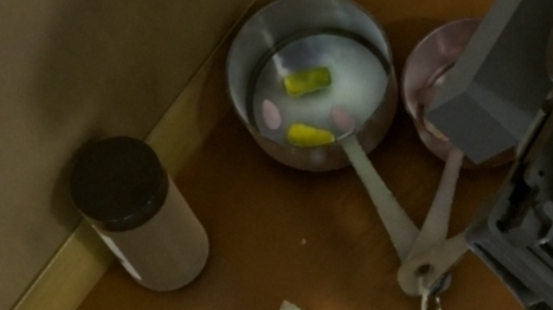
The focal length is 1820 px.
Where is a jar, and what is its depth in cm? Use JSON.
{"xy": [171, 231], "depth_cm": 86.1}
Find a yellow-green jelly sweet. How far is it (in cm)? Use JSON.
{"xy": [297, 84], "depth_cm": 92.3}
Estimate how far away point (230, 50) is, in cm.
89.8
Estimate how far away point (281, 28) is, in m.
0.93
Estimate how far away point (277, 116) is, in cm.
92.5
